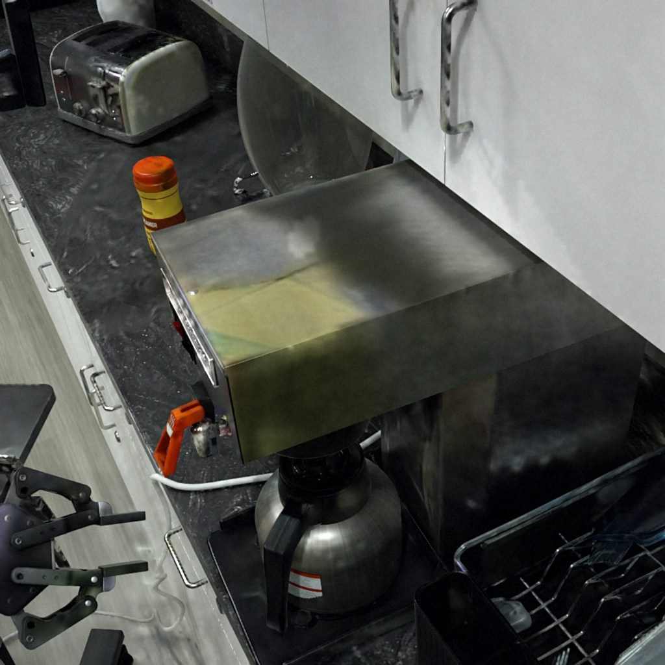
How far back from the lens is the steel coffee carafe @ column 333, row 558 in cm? Roughly 92.3 cm.
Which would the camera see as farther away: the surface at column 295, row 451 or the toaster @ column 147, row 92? The toaster @ column 147, row 92.
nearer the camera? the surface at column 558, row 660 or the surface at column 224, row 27 The surface at column 558, row 660.
